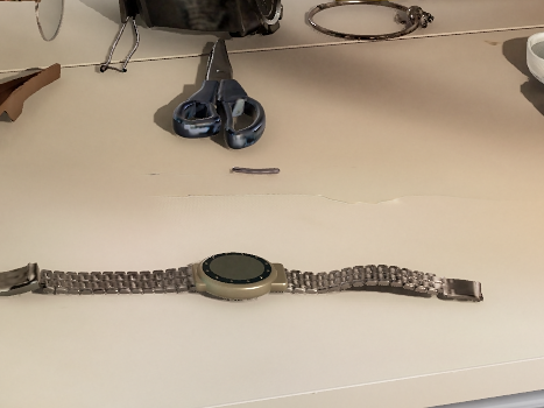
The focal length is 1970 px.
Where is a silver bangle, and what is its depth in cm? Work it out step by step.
Position in the image: (423, 16)
Endpoints: (307, 19), (433, 19)
Size in the image = 433 - 307 = 126 px
Physical size: about 7.5 cm
Depth = focal length * physical size / size in the image = 1970 * 7.5 / 126 = 117.3 cm
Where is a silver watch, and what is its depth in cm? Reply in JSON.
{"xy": [230, 282], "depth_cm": 82.5}
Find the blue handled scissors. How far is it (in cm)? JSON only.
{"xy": [210, 104], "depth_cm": 100.3}
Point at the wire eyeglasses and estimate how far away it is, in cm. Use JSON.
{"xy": [47, 14], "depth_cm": 108.7}
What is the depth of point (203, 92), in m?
1.02
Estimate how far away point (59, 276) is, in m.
0.83
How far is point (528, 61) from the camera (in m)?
1.09
